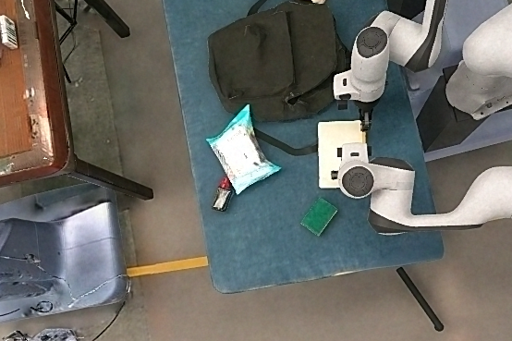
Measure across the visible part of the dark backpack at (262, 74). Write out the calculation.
True size ≈ 42.8 cm
Edges: (223, 107), (333, 17)
Size in the image = √((333 - 223)² + (107 - 17)²) = 142 px
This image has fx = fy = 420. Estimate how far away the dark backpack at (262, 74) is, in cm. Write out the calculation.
Distance from the camera = focal length · true size / size in the image = 420 · 42.8 / 142 = 126.6 cm
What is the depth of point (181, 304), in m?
2.130
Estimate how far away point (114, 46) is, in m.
2.280
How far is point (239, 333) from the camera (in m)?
2.083
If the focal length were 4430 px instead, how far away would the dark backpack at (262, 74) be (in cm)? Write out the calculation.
Distance from the camera = focal length · true size / size in the image = 4430 · 42.8 / 142 = 1335.2 cm
